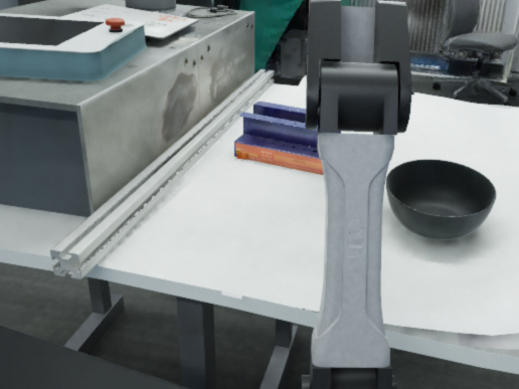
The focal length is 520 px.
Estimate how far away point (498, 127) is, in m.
1.251
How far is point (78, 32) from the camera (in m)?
0.864
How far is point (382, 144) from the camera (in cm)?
44.5
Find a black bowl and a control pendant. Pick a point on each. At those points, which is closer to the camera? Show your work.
Black bowl: at (437, 197), depth ≈ 89.5 cm
Control pendant: at (72, 45), depth ≈ 78.7 cm
Depths: 78.7 < 89.5
Closer to the camera: control pendant
